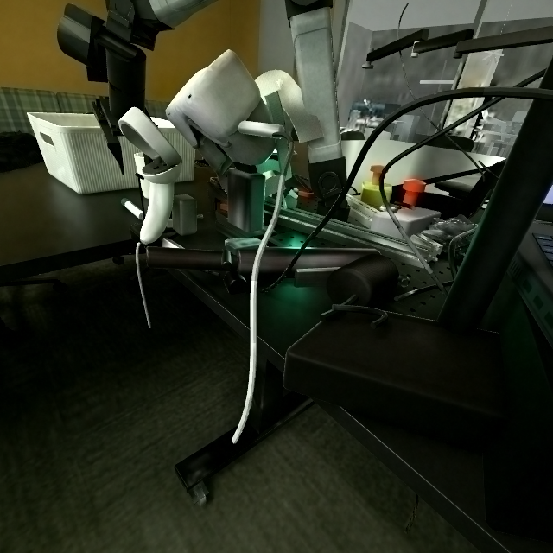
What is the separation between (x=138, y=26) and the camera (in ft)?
1.475

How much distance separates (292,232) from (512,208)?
0.350m

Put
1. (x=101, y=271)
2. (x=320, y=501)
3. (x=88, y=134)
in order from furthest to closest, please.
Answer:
(x=101, y=271)
(x=320, y=501)
(x=88, y=134)

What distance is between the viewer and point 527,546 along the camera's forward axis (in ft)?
0.556

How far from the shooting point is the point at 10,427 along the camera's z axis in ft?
3.185

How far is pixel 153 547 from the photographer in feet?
2.457

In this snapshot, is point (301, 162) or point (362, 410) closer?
point (362, 410)

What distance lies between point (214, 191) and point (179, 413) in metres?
0.830

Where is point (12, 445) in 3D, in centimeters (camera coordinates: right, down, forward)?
(-81.2, 52.0, 92.4)

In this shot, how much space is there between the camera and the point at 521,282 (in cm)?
24.4

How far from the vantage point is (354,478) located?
3.061ft

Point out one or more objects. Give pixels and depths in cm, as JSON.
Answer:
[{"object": "flat black box", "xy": [469, 373], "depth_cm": 22.1}, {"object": "white vr headset", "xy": [209, 117], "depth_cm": 35.4}, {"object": "white vr controller", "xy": [158, 149], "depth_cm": 39.0}]

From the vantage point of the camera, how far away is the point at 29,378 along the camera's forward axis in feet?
3.714

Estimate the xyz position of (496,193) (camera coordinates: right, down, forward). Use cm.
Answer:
(15.9, -6.0, 21.7)

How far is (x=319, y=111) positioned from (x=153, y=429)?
3.466 feet

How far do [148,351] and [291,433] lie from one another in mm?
700

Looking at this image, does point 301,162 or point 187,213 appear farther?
point 301,162

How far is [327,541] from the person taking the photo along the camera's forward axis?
791 millimetres
